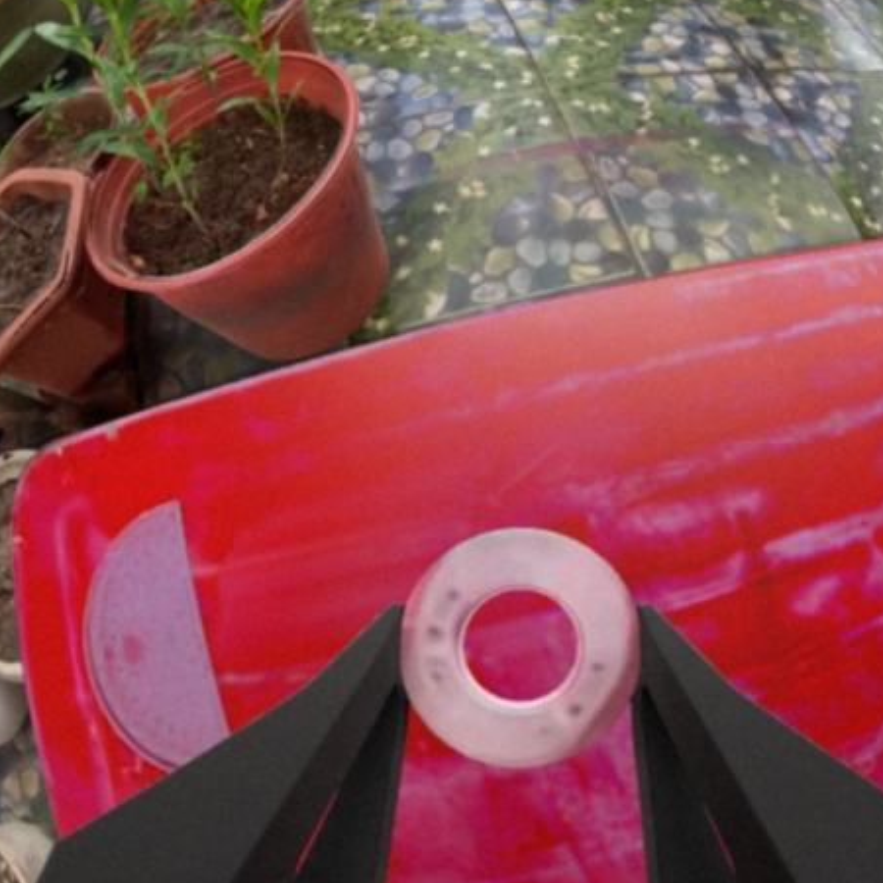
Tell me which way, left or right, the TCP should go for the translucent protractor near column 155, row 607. left
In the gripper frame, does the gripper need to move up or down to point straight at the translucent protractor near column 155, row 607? down
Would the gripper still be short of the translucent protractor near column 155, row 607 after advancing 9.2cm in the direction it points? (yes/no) no
